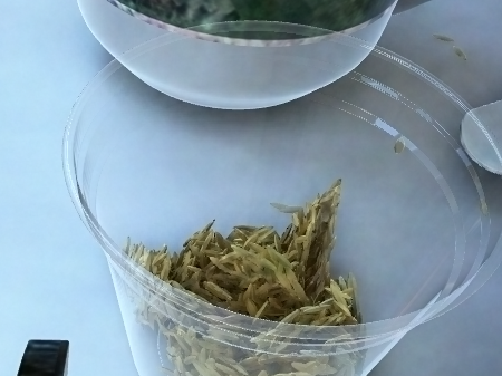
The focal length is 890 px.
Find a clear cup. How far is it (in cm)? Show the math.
Pixel: (370, 106)
Edge pixels: (122, 318), (423, 68)
Size in pixels = sqrt((423 - 122)^2 + (318 - 68)^2) = 391 px
Actual size ≈ 9.4 cm
Depth = focal length * actual size / size in pixels = 890 * 9.4 / 391 = 21.4 cm
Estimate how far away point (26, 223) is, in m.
0.27
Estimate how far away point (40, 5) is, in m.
0.35
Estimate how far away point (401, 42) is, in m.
0.34
